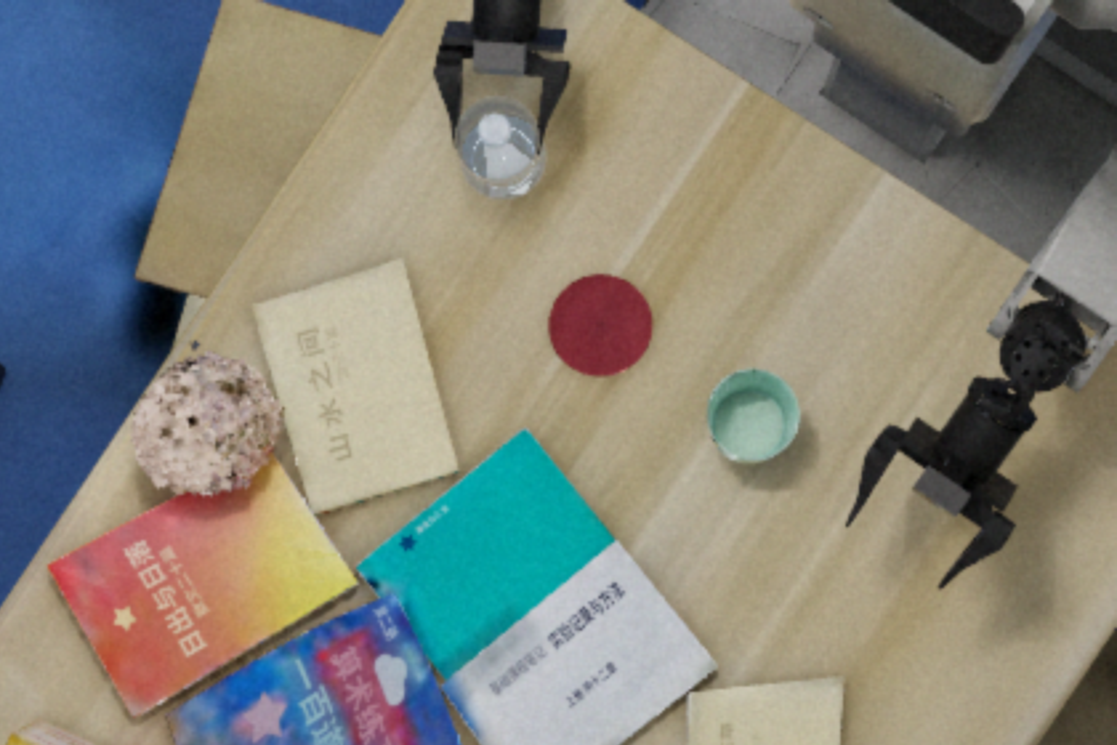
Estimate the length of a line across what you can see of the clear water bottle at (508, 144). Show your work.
Real size ≈ 6.8 cm
Edge pixels: (460, 157), (539, 137)
Size in the image = √((539 − 460)² + (157 − 137)²) = 81 px
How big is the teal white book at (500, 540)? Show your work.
Real size ≈ 18.4 cm
Edge pixels: (407, 618), (570, 484)
Size in the image = √((570 − 407)² + (618 − 484)²) = 211 px
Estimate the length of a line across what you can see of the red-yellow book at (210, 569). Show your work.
Real size ≈ 22.4 cm
Edge pixels: (90, 642), (310, 510)
Size in the image = √((310 − 90)² + (642 − 510)²) = 257 px
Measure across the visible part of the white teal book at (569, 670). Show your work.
Real size ≈ 14.0 cm
Edge pixels: (524, 614), (624, 740)
Size in the image = √((624 − 524)² + (740 − 614)²) = 161 px
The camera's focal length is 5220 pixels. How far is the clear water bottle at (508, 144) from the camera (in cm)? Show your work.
Depth = focal length × real size / size in the image = 5220 × 6.8 / 81 = 438.2 cm
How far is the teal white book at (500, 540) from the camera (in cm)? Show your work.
Depth = focal length × real size / size in the image = 5220 × 18.4 / 211 = 455.2 cm
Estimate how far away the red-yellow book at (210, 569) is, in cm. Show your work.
Depth = focal length × real size / size in the image = 5220 × 22.4 / 257 = 455.0 cm
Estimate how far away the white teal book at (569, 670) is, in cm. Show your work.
Depth = focal length × real size / size in the image = 5220 × 14.0 / 161 = 453.9 cm
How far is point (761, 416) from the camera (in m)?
4.56
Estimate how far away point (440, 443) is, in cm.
456.6
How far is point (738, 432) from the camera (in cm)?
456.4
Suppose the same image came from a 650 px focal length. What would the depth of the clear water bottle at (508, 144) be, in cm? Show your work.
Depth = focal length × real size / size in the image = 650 × 6.8 / 81 = 54.6 cm
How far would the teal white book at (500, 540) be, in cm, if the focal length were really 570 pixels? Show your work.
Depth = focal length × real size / size in the image = 570 × 18.4 / 211 = 49.7 cm
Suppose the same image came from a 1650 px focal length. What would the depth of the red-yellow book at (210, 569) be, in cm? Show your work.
Depth = focal length × real size / size in the image = 1650 × 22.4 / 257 = 143.8 cm
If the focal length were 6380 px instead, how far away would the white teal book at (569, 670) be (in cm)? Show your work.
Depth = focal length × real size / size in the image = 6380 × 14.0 / 161 = 554.8 cm
